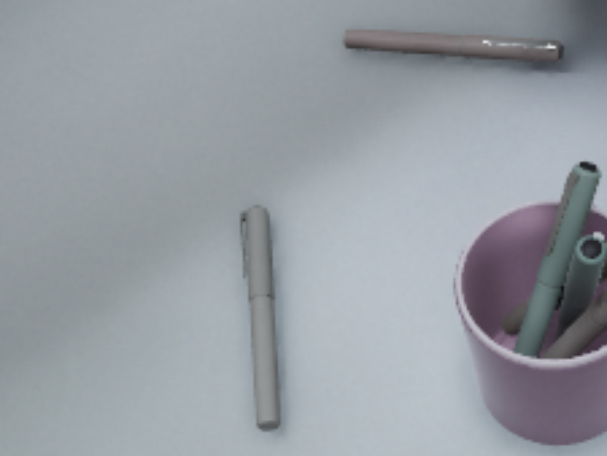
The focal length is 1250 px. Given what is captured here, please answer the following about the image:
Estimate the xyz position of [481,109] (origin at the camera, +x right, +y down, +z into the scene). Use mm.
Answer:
(109, -73, 756)

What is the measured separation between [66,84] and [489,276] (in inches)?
13.47

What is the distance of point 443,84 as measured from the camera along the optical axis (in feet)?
2.53

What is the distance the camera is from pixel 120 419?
68.3 cm

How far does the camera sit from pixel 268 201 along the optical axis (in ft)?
2.45

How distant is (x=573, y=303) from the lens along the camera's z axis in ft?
1.88

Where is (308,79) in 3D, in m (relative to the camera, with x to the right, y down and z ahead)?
(0.004, -0.094, 0.795)

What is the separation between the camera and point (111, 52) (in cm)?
84.0

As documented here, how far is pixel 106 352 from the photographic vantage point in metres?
0.71

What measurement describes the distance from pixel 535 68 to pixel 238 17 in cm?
20.3

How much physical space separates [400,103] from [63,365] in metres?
0.25

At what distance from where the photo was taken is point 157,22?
2.783ft

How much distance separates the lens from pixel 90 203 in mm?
771

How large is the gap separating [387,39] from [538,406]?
29.1 centimetres

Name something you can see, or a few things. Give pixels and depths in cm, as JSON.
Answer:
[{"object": "brownish mauve pen", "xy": [403, 44], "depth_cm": 78.2}, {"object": "light grey pen", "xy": [265, 387], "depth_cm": 66.2}, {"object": "grey green pen", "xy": [535, 319], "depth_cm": 60.5}]
